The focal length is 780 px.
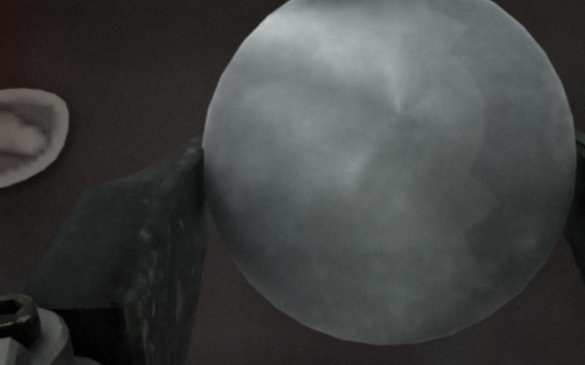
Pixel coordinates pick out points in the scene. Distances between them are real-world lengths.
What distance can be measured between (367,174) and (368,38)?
0.02 m

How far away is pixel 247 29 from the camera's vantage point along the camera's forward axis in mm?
223

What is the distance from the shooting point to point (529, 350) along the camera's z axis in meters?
0.20

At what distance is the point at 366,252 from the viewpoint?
9.6 cm

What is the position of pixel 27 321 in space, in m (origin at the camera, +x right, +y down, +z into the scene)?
(-0.022, 0.012, 0.067)

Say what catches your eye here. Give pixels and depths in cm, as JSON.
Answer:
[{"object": "sticker", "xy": [32, 129], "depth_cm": 22.1}]

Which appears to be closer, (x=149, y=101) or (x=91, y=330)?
(x=91, y=330)

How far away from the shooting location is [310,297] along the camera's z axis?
104mm

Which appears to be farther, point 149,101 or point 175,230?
point 149,101

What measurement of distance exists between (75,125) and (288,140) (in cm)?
13.9

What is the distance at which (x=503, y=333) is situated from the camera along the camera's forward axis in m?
0.20

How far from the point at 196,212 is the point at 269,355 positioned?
10.8 centimetres

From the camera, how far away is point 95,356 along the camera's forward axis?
0.259 ft

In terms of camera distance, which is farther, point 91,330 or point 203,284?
point 203,284

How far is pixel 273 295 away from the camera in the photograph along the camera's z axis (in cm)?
11.0

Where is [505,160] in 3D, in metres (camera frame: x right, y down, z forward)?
(0.026, -0.003, 0.096)

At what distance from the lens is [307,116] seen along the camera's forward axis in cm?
9.6
